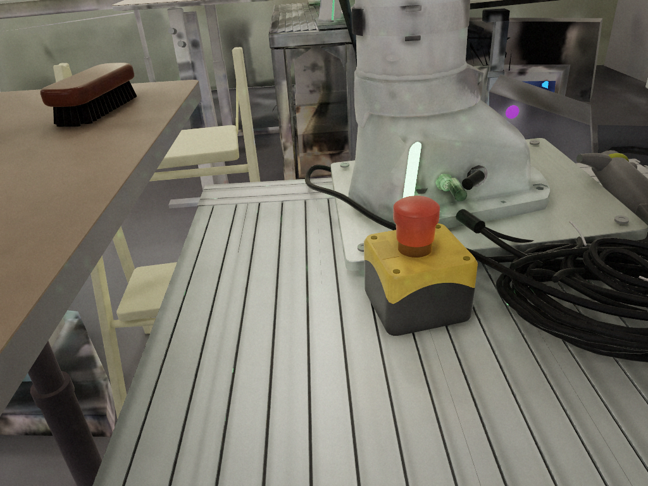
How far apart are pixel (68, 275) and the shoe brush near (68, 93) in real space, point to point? 0.300 metres
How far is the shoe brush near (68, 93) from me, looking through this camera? 0.530 metres
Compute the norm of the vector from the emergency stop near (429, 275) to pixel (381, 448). 0.138 metres
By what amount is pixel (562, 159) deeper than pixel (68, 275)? 0.336 metres
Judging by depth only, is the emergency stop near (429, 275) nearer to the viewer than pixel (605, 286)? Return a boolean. true
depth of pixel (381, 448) 0.342 metres
